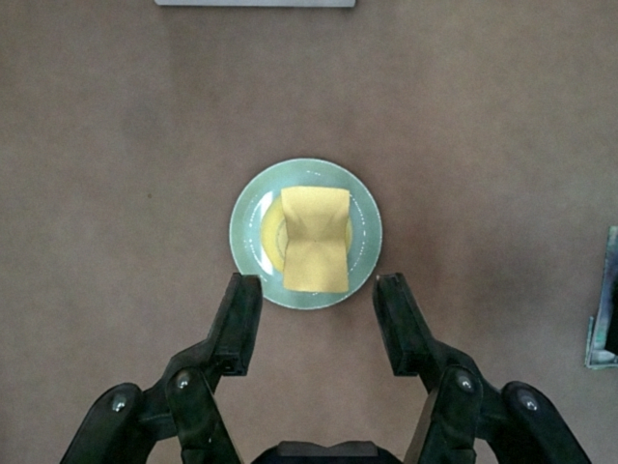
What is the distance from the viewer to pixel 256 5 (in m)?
0.257

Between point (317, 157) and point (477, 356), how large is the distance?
0.355 meters

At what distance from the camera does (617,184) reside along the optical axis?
28.4 centimetres

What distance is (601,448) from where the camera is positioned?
34.2cm

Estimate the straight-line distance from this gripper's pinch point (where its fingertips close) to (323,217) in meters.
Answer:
0.082

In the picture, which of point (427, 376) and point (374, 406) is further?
point (374, 406)

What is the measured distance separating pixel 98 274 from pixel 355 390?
39.4 cm

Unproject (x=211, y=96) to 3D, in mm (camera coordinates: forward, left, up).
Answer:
(273, 117, 163)

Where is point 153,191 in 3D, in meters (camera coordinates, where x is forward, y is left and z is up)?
(0.290, 0.200, 0.051)

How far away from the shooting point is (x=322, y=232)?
8.60 inches

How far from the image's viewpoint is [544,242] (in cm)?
29.6

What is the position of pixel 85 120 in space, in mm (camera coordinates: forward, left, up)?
(278, 275, 137)

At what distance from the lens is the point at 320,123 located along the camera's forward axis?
0.907 ft

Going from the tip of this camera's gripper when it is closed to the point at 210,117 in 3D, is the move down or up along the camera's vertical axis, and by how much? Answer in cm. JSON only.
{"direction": "up", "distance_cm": 16.6}

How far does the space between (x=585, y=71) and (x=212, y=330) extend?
1.525 ft

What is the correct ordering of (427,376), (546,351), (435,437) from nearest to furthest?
(435,437) < (427,376) < (546,351)

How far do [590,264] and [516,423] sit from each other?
14.95 inches

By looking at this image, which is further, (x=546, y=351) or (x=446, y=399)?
(x=546, y=351)

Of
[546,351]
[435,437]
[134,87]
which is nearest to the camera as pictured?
[435,437]

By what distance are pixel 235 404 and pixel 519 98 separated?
55.4 cm

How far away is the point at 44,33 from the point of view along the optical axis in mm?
264

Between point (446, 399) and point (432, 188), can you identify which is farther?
point (432, 188)

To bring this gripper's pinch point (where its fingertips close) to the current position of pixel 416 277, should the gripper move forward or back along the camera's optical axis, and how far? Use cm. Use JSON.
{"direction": "forward", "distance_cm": 15.8}

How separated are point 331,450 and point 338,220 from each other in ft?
0.553

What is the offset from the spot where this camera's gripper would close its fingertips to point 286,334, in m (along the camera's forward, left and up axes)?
(0.172, 0.037, -0.118)

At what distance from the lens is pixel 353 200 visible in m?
0.285

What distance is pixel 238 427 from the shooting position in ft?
1.121
